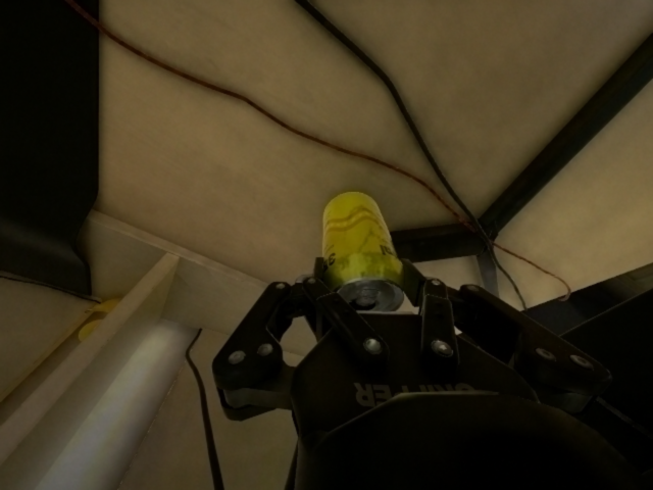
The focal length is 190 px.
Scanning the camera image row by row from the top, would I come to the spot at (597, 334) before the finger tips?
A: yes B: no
B
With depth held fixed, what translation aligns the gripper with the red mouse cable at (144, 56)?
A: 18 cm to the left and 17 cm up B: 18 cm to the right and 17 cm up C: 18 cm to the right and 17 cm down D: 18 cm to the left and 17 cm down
A
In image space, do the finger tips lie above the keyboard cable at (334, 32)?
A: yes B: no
B
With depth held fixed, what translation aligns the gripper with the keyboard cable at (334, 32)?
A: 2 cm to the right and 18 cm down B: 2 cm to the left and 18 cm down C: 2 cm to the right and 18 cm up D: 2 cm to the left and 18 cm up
D
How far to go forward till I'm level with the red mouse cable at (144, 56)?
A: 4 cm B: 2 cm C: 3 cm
A
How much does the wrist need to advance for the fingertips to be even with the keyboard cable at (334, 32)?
4 cm
